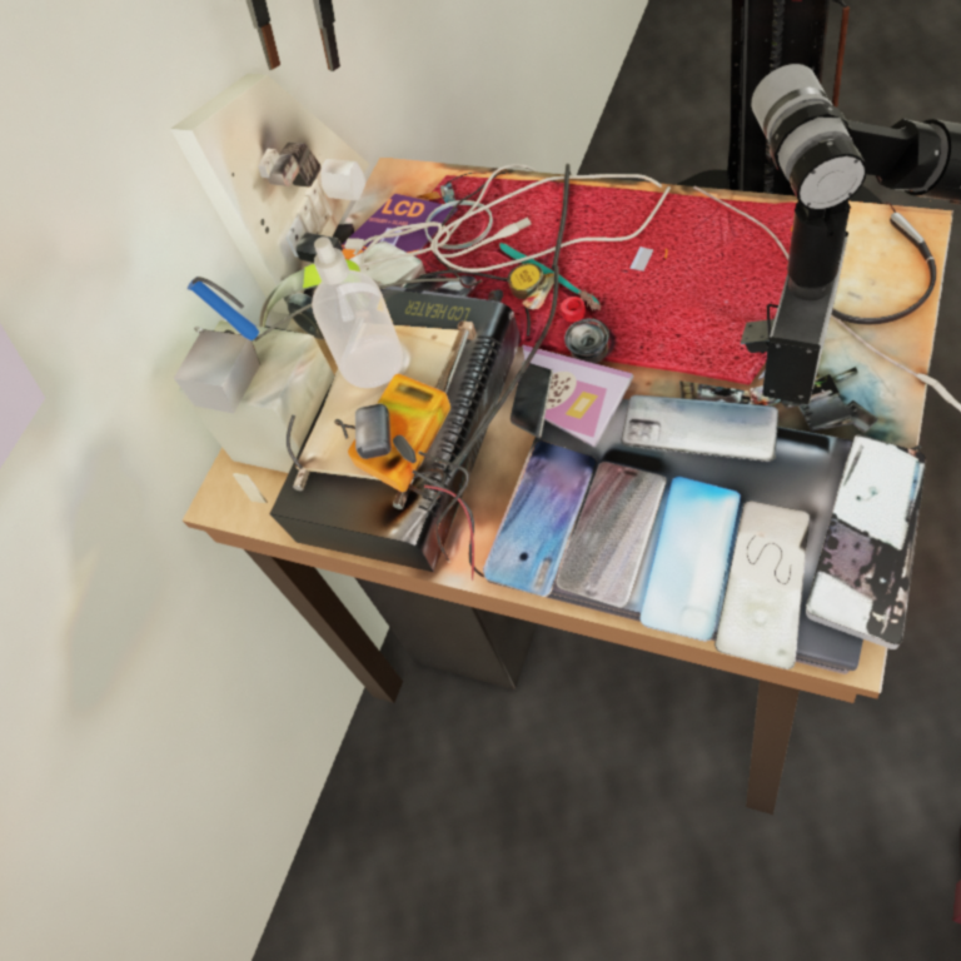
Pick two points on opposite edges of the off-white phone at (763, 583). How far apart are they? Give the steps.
Physical size ≈ 7.5 cm
Edges: (728, 576), (801, 591)
Size in the image = √((801 − 728)² + (591 − 576)²) = 75 px
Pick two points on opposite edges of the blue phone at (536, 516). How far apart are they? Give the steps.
Physical size ≈ 8.0 cm
Edges: (509, 507), (573, 530)
Size in the image = √((573 − 509)² + (530 − 507)²) = 68 px
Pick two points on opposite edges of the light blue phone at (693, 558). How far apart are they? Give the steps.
Physical size ≈ 7.6 cm
Edges: (655, 550), (726, 566)
Size in the image = √((726 − 655)² + (566 − 550)²) = 73 px
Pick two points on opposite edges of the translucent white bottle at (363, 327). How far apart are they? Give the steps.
Physical size ≈ 7.9 cm
Edges: (326, 343), (391, 317)
Size in the image = √((391 − 326)² + (343 − 317)²) = 70 px
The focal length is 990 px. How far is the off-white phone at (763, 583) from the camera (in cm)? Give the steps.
Depth = focal length × physical size ÷ size in the image = 990 × 7.5 ÷ 75 = 99.0 cm
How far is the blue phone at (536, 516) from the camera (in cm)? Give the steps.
Depth = focal length × physical size ÷ size in the image = 990 × 8.0 ÷ 68 = 116.5 cm
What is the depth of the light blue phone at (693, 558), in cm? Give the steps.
Depth = focal length × physical size ÷ size in the image = 990 × 7.6 ÷ 73 = 103.1 cm
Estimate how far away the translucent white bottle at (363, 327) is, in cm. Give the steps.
Depth = focal length × physical size ÷ size in the image = 990 × 7.9 ÷ 70 = 111.7 cm
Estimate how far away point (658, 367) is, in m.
1.22
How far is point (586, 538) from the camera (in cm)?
109.0
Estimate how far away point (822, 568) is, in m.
1.01
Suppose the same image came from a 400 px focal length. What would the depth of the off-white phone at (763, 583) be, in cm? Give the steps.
Depth = focal length × physical size ÷ size in the image = 400 × 7.5 ÷ 75 = 40.0 cm
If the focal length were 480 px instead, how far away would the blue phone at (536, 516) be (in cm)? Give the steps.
Depth = focal length × physical size ÷ size in the image = 480 × 8.0 ÷ 68 = 56.5 cm
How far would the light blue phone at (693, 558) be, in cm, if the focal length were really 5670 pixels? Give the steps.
Depth = focal length × physical size ÷ size in the image = 5670 × 7.6 ÷ 73 = 590.3 cm
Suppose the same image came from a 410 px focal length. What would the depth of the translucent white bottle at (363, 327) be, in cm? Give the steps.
Depth = focal length × physical size ÷ size in the image = 410 × 7.9 ÷ 70 = 46.3 cm
